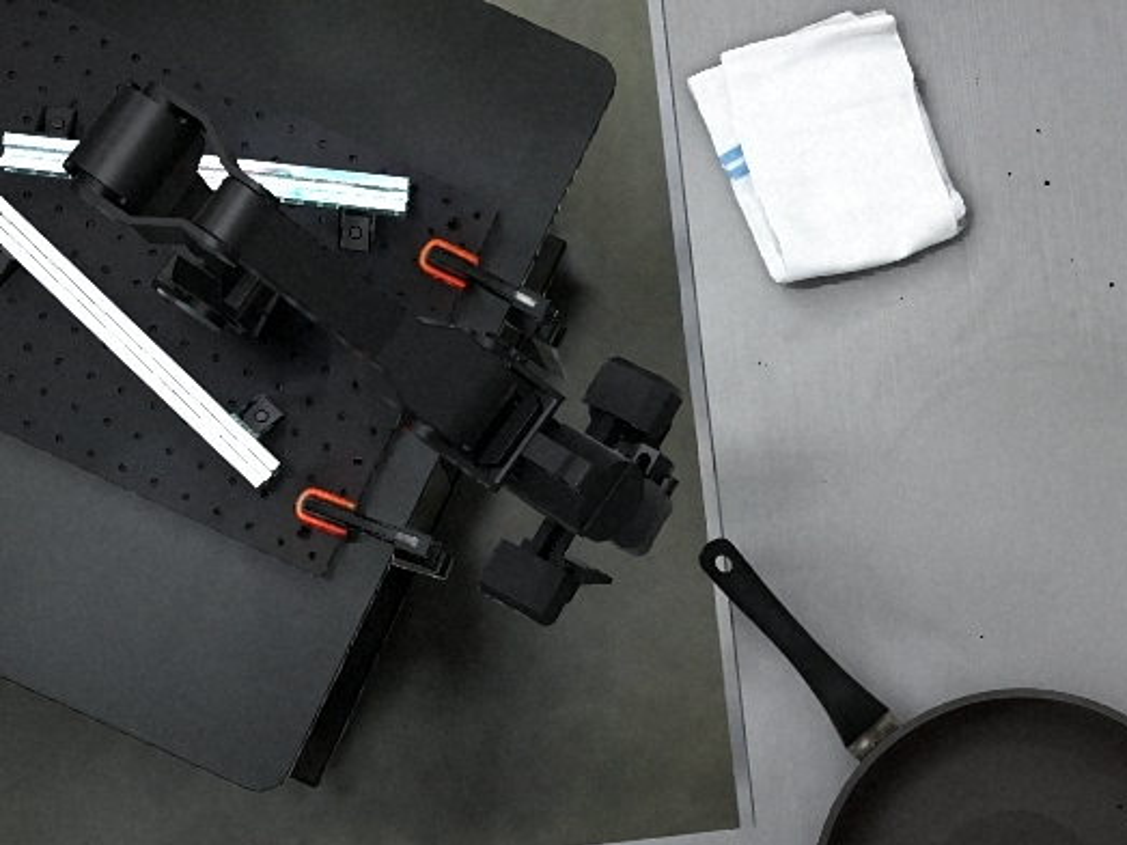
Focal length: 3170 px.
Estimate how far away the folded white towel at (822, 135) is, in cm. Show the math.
Actual size ≈ 19.0 cm
Edge pixels: (785, 36), (871, 267)
Size in the image = sqrt((871 - 785)^2 + (267 - 36)^2) = 246 px
Depth = focal length * actual size / size in the image = 3170 * 19.0 / 246 = 244.8 cm
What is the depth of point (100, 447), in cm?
231.7
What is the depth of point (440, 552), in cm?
237.0
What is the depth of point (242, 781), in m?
2.31
